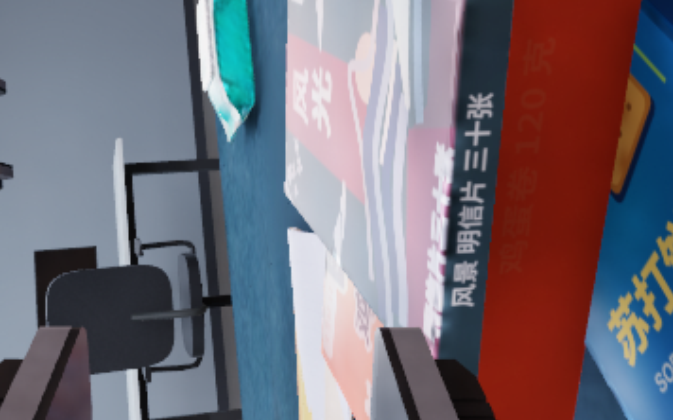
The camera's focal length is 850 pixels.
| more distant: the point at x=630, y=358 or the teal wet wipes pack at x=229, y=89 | the teal wet wipes pack at x=229, y=89 |
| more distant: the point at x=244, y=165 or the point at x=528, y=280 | the point at x=244, y=165 |
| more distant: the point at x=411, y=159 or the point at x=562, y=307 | the point at x=562, y=307 |
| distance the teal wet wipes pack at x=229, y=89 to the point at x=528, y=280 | 27.0 inches |
